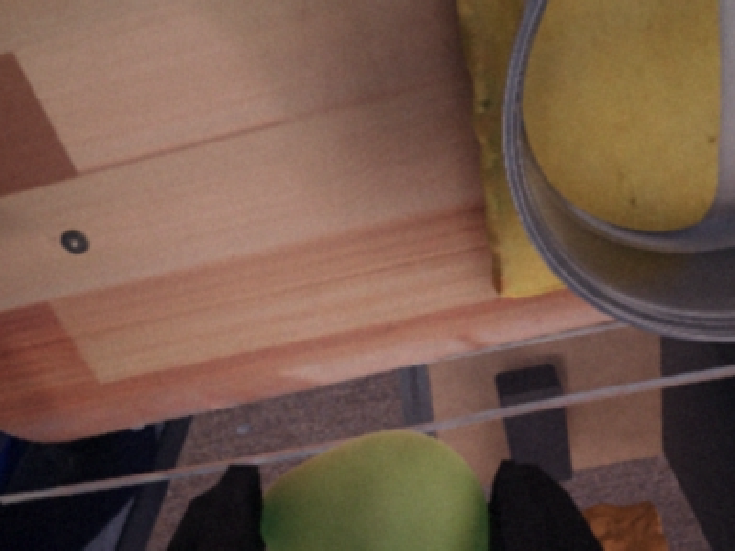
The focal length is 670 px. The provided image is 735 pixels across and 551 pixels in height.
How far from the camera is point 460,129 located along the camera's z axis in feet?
0.49

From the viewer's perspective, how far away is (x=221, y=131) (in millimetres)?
149

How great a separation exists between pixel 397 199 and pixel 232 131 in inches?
1.62

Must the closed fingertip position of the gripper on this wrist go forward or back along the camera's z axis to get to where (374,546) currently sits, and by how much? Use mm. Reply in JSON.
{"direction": "back", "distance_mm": 21}

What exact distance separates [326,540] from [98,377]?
0.11m

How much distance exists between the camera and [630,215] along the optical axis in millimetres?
154

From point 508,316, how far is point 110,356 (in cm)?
10.9

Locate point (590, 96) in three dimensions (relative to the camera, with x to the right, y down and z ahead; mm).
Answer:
(46, -37, 138)

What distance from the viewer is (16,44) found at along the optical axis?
13.8 cm

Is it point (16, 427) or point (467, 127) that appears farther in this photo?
point (16, 427)

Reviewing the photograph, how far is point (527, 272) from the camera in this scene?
16.3cm

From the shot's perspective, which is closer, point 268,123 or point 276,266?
point 268,123

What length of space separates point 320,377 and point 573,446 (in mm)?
602

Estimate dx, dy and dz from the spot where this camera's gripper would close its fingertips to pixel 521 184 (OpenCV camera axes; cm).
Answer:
(2.6, -5.6, 0.1)

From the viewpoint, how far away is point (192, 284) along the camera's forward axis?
172 mm

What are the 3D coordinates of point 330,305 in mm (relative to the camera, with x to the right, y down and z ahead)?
(-10, 8, 176)

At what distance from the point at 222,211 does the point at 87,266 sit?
0.129 ft

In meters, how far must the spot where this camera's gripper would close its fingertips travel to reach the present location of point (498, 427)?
0.61

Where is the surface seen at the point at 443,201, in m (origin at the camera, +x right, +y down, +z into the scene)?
(0.018, -0.018, 0.160)

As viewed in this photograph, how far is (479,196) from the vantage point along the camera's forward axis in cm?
15.9

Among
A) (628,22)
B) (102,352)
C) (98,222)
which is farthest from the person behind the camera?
(102,352)

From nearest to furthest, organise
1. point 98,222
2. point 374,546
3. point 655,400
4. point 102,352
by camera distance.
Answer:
point 374,546, point 98,222, point 102,352, point 655,400

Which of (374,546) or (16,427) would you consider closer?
(374,546)

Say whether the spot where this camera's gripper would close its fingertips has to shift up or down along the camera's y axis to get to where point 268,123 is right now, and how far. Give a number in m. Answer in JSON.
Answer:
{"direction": "up", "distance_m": 0.074}

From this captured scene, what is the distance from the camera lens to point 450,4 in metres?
0.14

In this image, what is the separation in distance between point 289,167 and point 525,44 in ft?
0.22

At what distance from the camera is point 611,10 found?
12.9 centimetres
